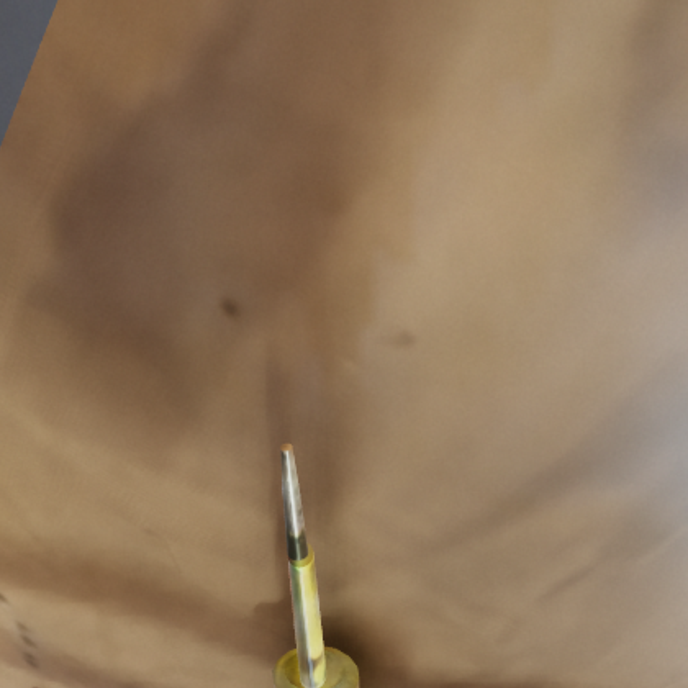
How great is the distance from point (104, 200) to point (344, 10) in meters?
0.044

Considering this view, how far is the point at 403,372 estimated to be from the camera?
0.111 meters

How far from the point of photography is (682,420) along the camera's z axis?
10.3cm

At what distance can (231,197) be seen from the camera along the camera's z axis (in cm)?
10.3

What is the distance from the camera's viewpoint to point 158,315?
118 mm

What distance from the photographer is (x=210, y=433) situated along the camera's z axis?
128 millimetres

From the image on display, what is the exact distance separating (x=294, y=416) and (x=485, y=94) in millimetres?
56

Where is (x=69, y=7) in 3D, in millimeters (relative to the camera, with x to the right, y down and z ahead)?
(-35, -42, 94)

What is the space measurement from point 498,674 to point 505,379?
0.068 metres

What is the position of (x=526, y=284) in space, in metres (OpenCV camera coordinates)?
(0.022, -0.007, 0.098)

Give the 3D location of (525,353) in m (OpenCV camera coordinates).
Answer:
(0.023, 0.001, 0.104)

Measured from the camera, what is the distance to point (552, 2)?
0.259 ft

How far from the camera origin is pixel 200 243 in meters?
0.108

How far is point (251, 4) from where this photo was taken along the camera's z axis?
0.088 m

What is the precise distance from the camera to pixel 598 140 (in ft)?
0.282
